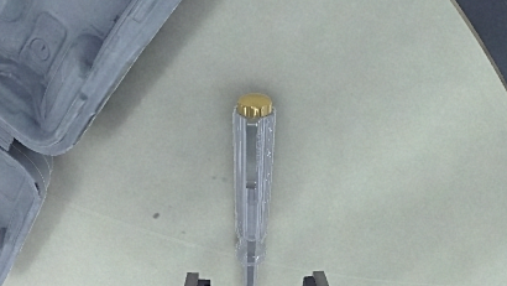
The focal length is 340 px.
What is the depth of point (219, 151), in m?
0.118
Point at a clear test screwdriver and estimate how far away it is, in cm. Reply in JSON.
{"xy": [249, 166], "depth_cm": 10.5}
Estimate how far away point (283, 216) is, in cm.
13.2
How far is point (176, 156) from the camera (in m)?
0.119
